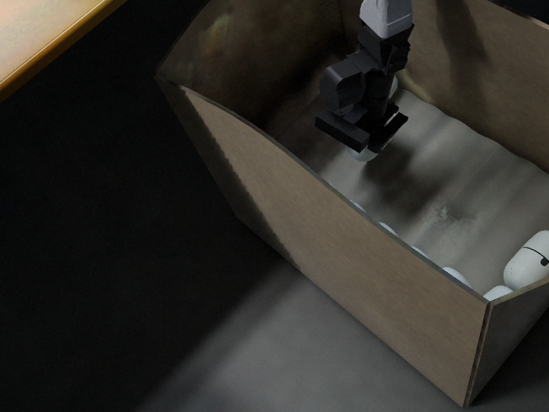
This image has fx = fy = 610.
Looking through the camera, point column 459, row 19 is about 98.1cm away.
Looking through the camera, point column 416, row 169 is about 121.6cm away.
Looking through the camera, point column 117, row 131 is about 158.9cm away.
